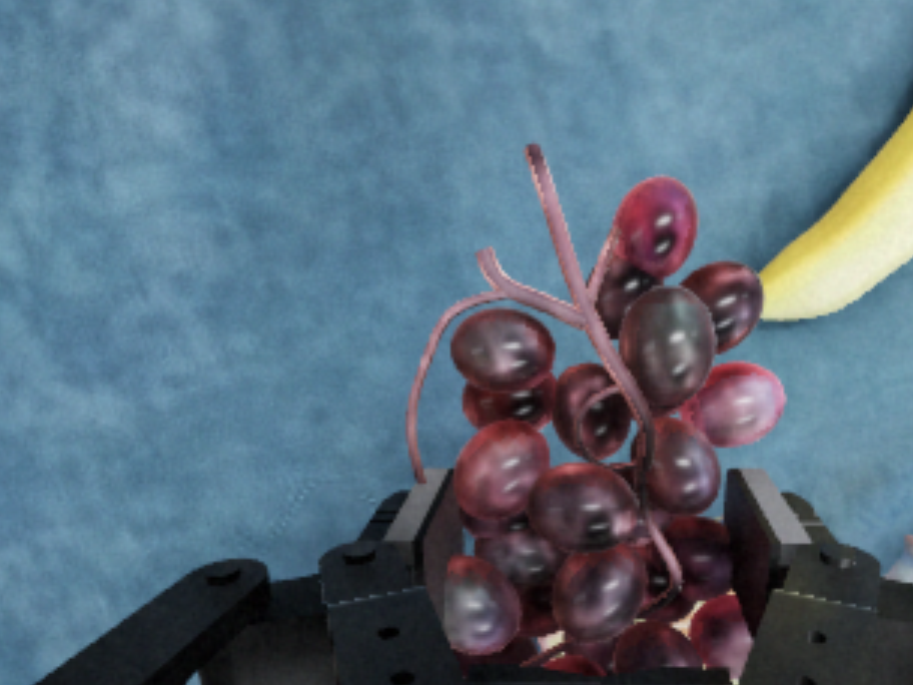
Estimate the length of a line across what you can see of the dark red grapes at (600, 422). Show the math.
Physical size ≈ 6.6 cm
Endpoints: (408, 397), (750, 442)
Size in the image = √((750 − 408)² + (442 − 397)²) = 345 px
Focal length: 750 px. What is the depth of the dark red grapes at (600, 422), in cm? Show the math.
Distance = focal length × physical size ÷ size in the image = 750 × 6.6 ÷ 345 = 14.3 cm
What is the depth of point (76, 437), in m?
0.326
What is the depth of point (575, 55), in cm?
29.0
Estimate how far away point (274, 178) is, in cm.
30.4
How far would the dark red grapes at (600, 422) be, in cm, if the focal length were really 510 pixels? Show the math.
Distance = focal length × physical size ÷ size in the image = 510 × 6.6 ÷ 345 = 9.8 cm
